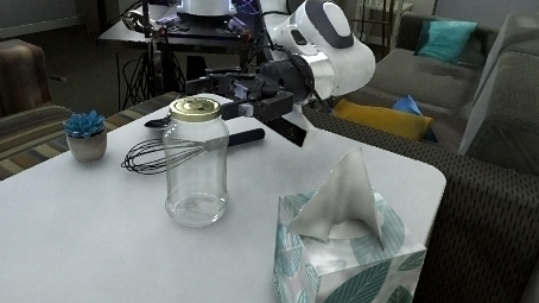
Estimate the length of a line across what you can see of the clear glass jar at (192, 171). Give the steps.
Real size ~ 7.9 cm
Opposite edges: (166, 171), (226, 171)
Apparent size = 226 - 166 = 60 px
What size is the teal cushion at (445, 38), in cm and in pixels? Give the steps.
Real size ~ 21.7 cm
Opposite edges: (421, 33), (466, 44)
Apparent size = sqrt((466 - 421)**2 + (44 - 33)**2) = 46 px
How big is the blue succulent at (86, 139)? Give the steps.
Real size ~ 8.4 cm
Opposite edges: (82, 114), (91, 162)
Apparent size = sqrt((91 - 82)**2 + (162 - 114)**2) = 49 px
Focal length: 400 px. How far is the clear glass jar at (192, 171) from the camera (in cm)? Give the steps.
Distance from the camera = focal length * real size / apparent size = 400 * 7.9 / 60 = 52.7 cm
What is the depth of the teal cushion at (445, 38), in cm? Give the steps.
Distance from the camera = focal length * real size / apparent size = 400 * 21.7 / 46 = 188.7 cm
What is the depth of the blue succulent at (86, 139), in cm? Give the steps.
Distance from the camera = focal length * real size / apparent size = 400 * 8.4 / 49 = 68.6 cm
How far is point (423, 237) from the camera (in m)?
0.582
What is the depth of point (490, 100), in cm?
100.9
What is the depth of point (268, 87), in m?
0.577
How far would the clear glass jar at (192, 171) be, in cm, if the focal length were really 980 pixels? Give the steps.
Distance from the camera = focal length * real size / apparent size = 980 * 7.9 / 60 = 129.0 cm
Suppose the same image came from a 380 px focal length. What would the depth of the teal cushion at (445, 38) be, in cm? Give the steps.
Distance from the camera = focal length * real size / apparent size = 380 * 21.7 / 46 = 179.3 cm
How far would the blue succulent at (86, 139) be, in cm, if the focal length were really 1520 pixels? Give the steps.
Distance from the camera = focal length * real size / apparent size = 1520 * 8.4 / 49 = 260.6 cm
